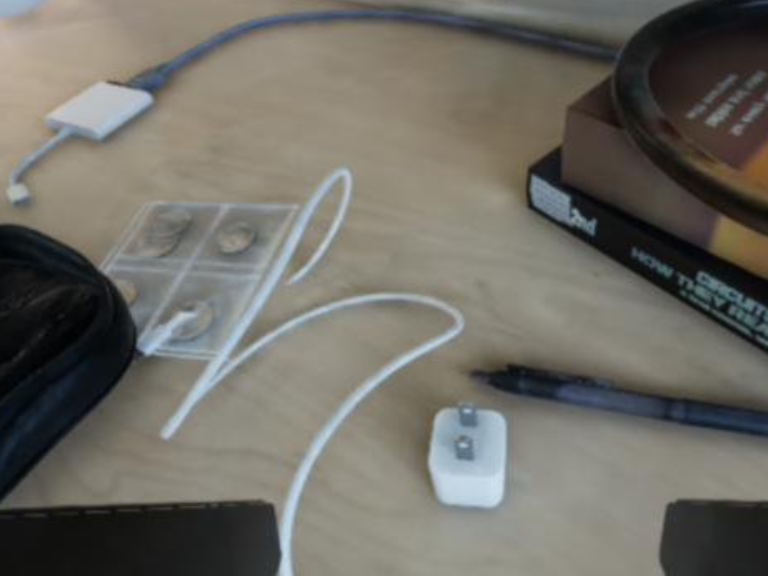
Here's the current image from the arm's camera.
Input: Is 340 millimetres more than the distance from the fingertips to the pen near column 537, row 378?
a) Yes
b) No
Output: a
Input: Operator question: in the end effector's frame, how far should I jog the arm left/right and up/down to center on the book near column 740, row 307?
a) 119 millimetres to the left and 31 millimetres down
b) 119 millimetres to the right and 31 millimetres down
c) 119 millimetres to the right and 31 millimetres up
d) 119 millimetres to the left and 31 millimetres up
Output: b
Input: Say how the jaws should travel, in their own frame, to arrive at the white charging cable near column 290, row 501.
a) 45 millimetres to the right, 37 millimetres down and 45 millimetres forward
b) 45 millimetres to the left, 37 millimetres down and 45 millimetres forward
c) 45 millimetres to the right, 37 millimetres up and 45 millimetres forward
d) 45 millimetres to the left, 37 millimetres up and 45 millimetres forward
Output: b
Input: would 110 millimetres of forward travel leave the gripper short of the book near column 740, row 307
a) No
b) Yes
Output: b
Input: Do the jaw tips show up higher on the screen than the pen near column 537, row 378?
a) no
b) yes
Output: a
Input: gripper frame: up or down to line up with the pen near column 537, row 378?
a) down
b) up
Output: a
